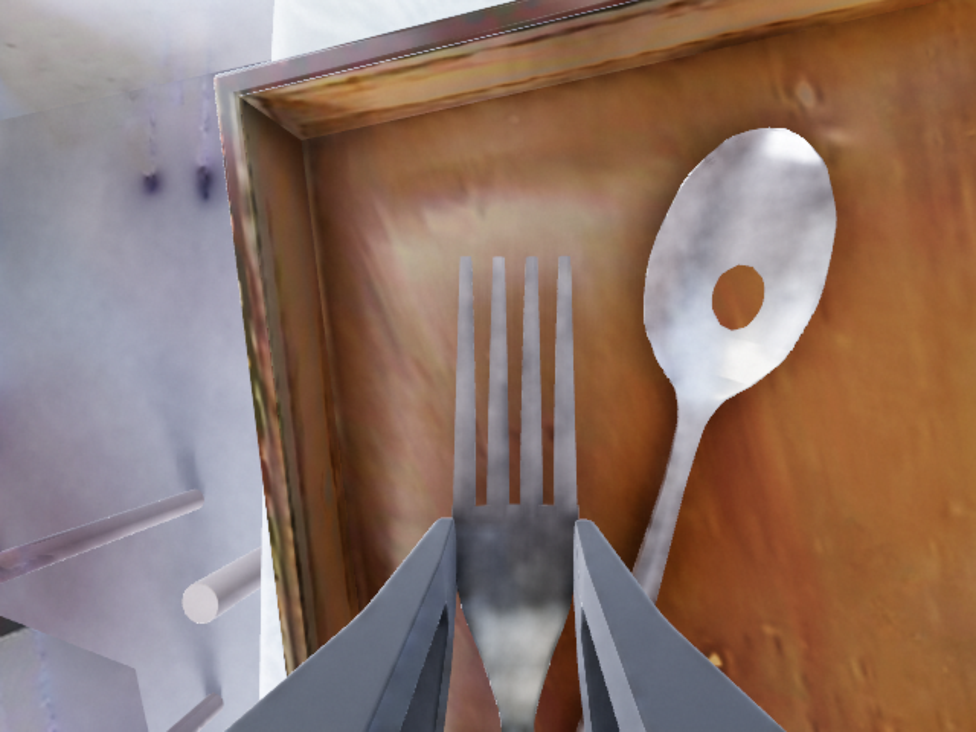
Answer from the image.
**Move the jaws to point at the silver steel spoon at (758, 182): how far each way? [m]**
right: 0.050, up: 0.058

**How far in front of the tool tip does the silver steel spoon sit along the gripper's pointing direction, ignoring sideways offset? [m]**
0.049

